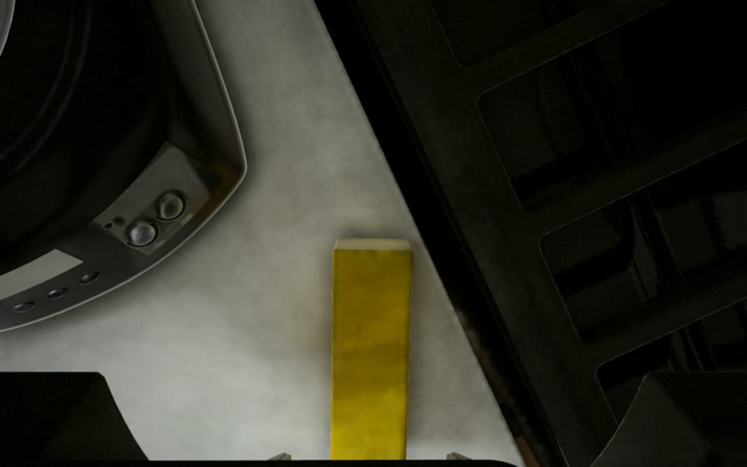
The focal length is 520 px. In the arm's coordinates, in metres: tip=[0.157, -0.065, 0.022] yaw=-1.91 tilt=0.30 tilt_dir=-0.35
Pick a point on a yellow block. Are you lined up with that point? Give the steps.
Yellow block: pixel (380, 273)
Going straight down, the gripper lands at: (368, 407)
Offset right in the picture ≈ 0.004 m
Offset up in the picture ≈ 0.050 m
Picture right, in the arm's axes = (cos(yaw), sin(yaw)) = (cos(-1.91), sin(-1.91)) = (-0.333, -0.943)
Picture up, in the arm's axes = (-sin(yaw), cos(yaw)) = (0.943, -0.333)
Move = offset right * picture right + offset up * picture up = 0.004 * (-0.333, -0.943) + 0.050 * (0.943, -0.333) = (0.046, -0.020) m
Target = tip + move = (0.157, -0.065) + (0.046, -0.020) = (0.203, -0.085) m
Distance to move = sqrt(0.046^2 + (-0.020)^2) = 0.050 m
Lined up (within 0.02 m)? 0.050 >= 0.02, so no
